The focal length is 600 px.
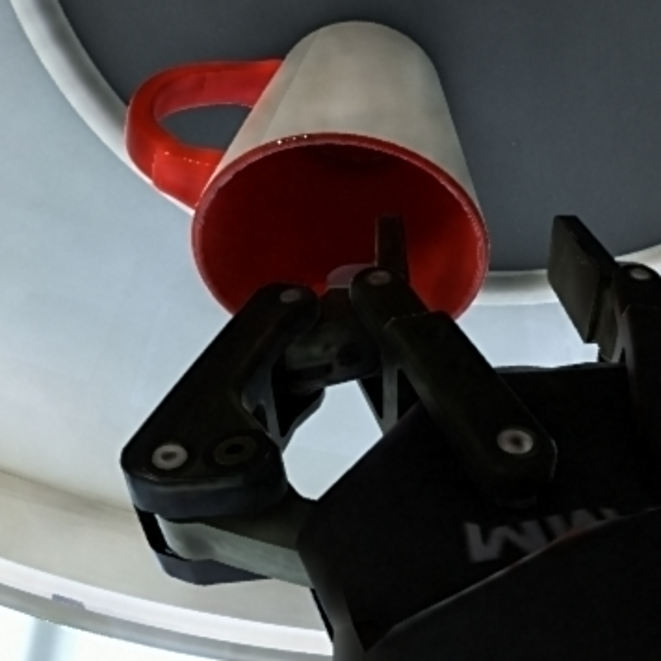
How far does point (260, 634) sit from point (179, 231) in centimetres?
59.0

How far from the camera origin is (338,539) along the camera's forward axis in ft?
0.238

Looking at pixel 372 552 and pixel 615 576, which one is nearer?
pixel 615 576

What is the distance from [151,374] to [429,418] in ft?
1.314

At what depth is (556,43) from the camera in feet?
0.707

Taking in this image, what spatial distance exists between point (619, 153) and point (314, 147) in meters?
0.146

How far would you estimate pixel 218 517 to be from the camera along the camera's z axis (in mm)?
84

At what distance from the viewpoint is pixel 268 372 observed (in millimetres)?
107

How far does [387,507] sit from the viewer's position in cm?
7.6

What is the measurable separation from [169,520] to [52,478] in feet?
2.149

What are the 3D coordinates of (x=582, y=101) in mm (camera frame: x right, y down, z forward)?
(111, -102, 234)

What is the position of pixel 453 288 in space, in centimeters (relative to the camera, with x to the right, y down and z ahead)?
(4.0, -1.4, 19.1)

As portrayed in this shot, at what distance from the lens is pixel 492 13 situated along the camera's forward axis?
210 millimetres

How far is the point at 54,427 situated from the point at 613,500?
22.57 inches

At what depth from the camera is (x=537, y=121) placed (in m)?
0.245

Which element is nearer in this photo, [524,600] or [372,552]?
[524,600]

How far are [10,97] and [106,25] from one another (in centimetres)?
9.5

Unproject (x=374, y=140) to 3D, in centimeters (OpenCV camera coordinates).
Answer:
(1.0, -4.7, 14.2)

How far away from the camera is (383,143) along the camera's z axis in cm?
14.2

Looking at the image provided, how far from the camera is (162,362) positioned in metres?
0.446
